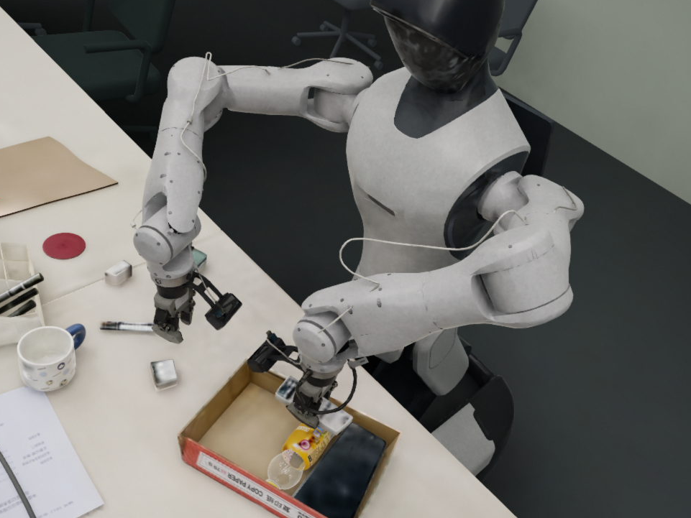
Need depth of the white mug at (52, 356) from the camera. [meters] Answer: Its depth is about 1.31 m.
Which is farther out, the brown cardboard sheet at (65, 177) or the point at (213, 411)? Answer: The more distant is the brown cardboard sheet at (65, 177).
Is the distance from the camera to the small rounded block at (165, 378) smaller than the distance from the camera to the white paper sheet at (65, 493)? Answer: no
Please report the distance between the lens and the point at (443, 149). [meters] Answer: Roughly 1.11 m from the viewpoint.
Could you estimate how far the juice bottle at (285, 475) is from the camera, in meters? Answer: 1.17 m from the camera.
